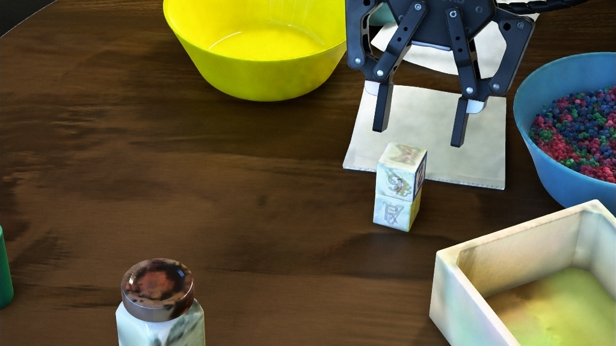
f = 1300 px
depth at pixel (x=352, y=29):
96.7 cm
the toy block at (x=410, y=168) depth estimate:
95.8 cm
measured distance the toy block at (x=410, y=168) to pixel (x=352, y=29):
11.2 cm
